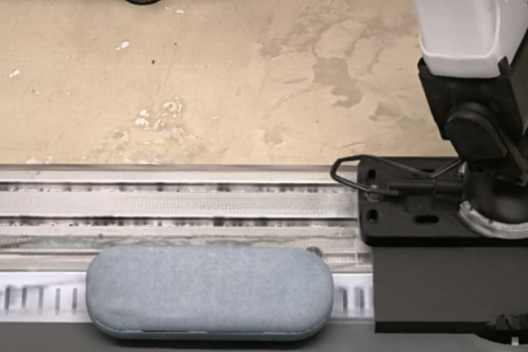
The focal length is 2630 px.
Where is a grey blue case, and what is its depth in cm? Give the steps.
Pixel: (261, 301)
Endpoints: (85, 291), (333, 294)
Size in the image = √((333 − 85)² + (294 − 291)²) = 248 px
Physical size ≈ 16.0 cm
Distance from the camera = focal length × physical size / size in the image = 2630 × 16.0 / 248 = 169.7 cm
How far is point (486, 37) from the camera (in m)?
1.62
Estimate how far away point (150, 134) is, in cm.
182.1
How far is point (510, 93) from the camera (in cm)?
163.6
